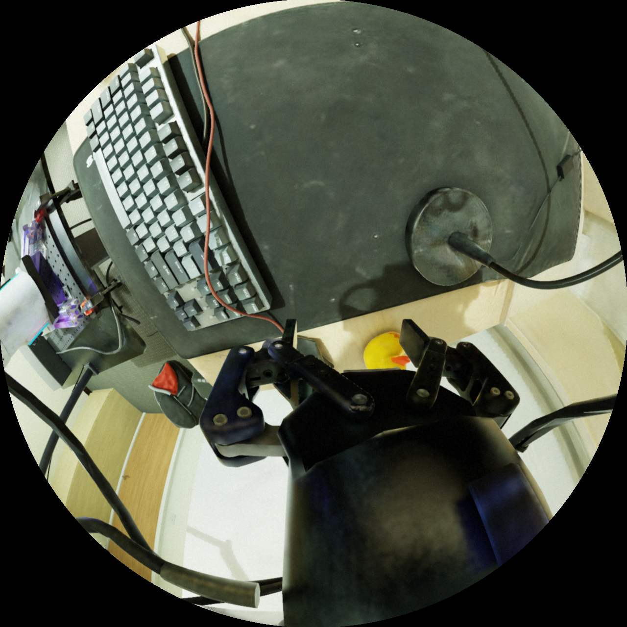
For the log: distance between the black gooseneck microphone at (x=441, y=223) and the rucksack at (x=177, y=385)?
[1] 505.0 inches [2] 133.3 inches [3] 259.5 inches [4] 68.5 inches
[4] 68.5 inches
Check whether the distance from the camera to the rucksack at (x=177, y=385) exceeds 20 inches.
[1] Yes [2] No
[1] Yes
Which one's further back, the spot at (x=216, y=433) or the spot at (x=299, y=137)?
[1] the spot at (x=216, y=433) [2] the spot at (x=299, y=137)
[2] the spot at (x=299, y=137)
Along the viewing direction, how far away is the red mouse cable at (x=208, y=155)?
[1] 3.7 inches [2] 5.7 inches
[2] 5.7 inches
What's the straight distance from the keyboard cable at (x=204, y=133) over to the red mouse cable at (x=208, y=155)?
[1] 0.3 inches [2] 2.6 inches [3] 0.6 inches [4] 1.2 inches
[4] 1.2 inches
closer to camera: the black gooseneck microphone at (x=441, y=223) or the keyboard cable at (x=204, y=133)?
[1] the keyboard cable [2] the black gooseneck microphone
[1] the keyboard cable
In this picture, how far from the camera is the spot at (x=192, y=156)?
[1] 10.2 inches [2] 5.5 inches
[2] 5.5 inches
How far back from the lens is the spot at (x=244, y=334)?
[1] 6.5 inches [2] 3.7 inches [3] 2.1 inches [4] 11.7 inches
[4] 11.7 inches
